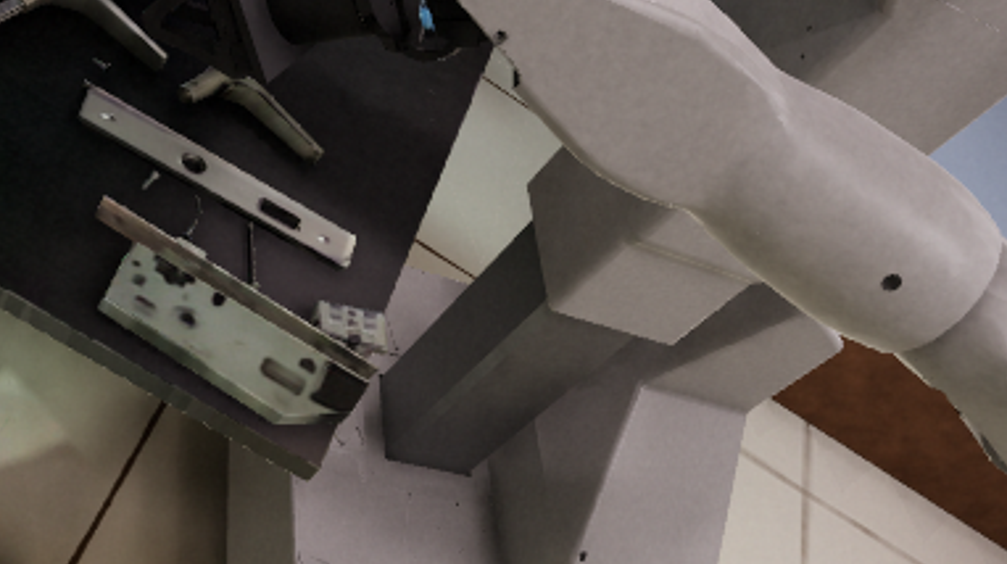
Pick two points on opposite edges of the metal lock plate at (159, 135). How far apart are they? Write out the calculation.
True size: about 18.3 cm
Opposite edges: (84, 101), (350, 253)
Size in pixels = sqrt((350 - 84)^2 + (253 - 101)^2) = 306 px
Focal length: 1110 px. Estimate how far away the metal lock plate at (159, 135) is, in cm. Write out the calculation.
Distance from the camera = focal length * true size / size in pixels = 1110 * 18.3 / 306 = 66.4 cm
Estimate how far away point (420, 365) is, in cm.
129.2
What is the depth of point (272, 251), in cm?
67.9
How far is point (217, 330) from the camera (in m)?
0.605
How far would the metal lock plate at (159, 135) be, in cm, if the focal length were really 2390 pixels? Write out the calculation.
Distance from the camera = focal length * true size / size in pixels = 2390 * 18.3 / 306 = 142.9 cm
